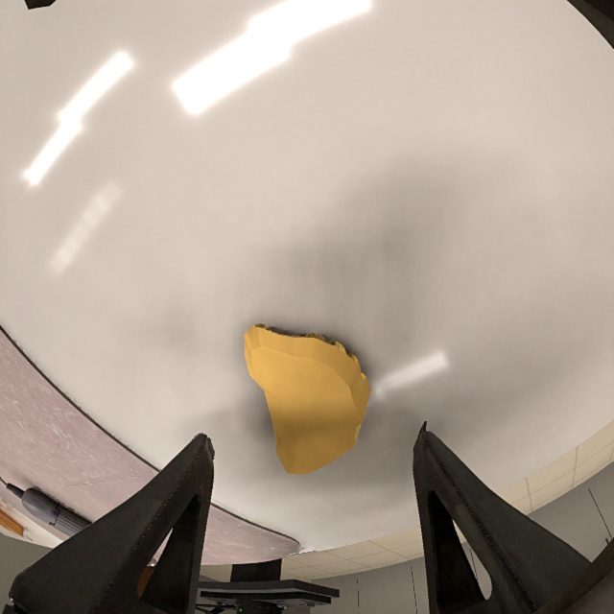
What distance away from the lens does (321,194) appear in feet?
0.27

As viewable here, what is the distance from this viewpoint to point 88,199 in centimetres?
8.1

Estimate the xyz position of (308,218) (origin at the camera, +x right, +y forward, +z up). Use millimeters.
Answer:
(0, 84, 24)

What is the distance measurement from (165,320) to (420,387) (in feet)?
0.31

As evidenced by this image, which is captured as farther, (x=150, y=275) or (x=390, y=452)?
(x=390, y=452)

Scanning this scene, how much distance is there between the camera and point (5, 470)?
0.684 feet

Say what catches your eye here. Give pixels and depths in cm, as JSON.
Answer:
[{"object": "grey rotary handpiece", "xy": [39, 503], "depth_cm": 19.5}, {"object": "yellow plaster dental cast", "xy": [292, 373], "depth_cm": 9.8}]

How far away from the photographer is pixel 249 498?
16.0 centimetres

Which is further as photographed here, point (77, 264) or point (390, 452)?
point (390, 452)

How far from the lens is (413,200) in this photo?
0.08 metres

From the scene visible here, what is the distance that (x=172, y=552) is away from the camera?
0.07m

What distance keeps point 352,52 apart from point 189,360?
4.35 inches

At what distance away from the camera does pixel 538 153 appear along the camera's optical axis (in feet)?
0.23

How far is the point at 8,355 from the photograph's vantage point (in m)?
0.11

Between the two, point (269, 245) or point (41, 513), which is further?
point (41, 513)

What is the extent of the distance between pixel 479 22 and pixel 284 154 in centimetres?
6.9

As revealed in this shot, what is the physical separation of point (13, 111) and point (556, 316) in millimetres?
216

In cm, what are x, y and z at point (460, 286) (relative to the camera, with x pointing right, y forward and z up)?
(4.9, 9.2, 0.7)
